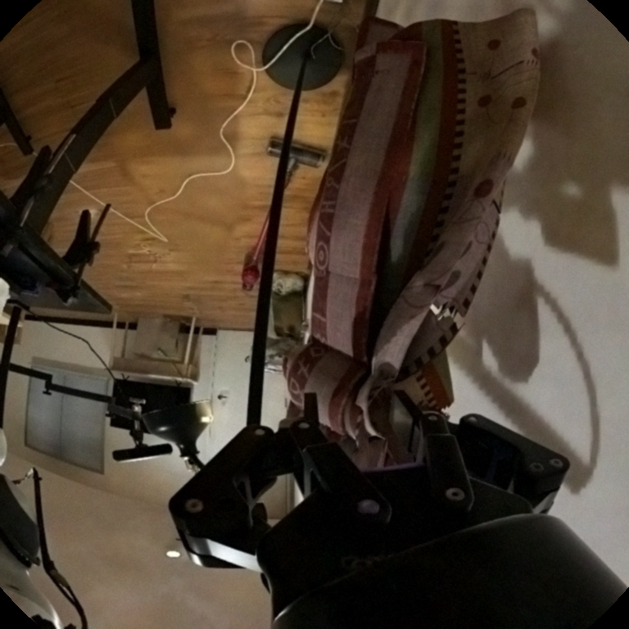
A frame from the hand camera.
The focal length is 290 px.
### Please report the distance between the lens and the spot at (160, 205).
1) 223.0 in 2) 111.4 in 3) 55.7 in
3)

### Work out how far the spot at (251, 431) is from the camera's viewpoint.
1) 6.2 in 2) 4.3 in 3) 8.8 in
2)

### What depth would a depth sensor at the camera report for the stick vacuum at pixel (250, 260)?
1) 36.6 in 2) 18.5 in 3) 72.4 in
3)

